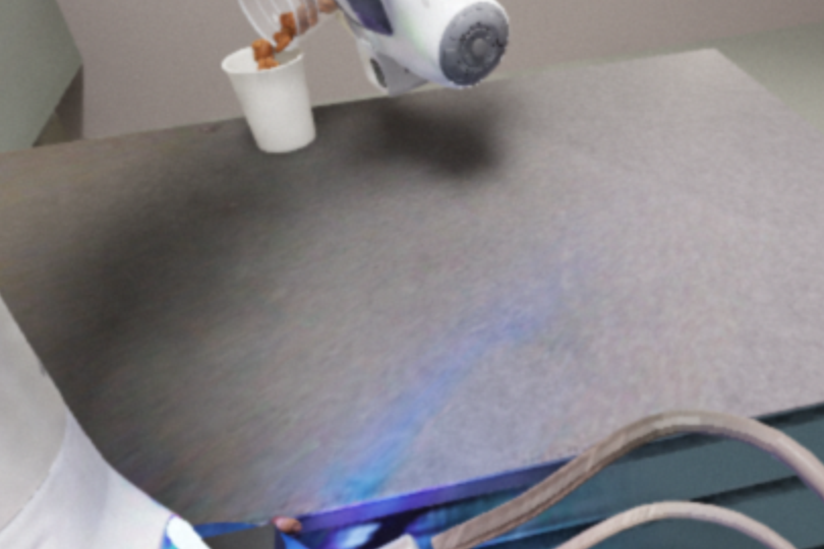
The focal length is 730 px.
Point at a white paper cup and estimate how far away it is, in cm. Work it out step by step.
Pixel: (281, 88)
Opposite edges: (240, 103), (309, 93)
Size in pixels = √((309 - 240)² + (103 - 93)²) = 70 px
Actual size ≈ 7.0 cm
Distance = focal length · actual size / size in pixels = 730 · 7.0 / 70 = 73.0 cm
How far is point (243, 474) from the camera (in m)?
0.445
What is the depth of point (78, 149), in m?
0.829
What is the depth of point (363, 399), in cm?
48.9
